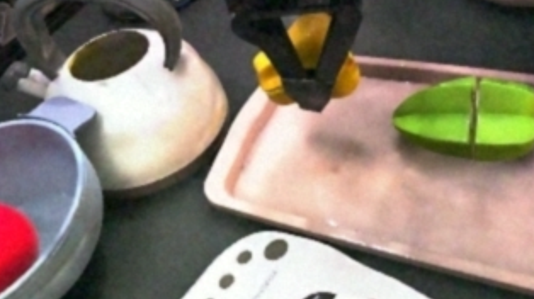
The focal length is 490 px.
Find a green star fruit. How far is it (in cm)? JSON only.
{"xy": [516, 123], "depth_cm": 25.3}
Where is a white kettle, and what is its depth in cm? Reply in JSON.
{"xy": [145, 138], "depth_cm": 29.1}
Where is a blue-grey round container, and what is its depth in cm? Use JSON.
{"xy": [21, 174], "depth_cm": 30.9}
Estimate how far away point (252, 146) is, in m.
0.321
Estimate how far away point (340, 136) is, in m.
0.311
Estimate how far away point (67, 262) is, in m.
0.236
